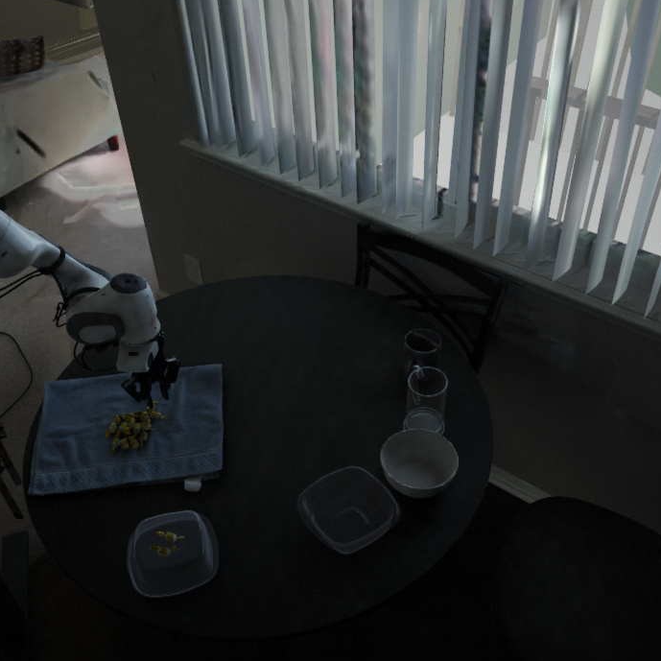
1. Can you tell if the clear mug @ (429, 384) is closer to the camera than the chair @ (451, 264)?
yep
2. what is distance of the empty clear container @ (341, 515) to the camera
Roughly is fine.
about 1.6 metres
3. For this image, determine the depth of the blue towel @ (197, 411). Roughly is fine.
about 1.8 metres
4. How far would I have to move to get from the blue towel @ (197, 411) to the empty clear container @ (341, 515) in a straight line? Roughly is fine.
about 0.4 metres
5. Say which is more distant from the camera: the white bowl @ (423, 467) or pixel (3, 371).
pixel (3, 371)
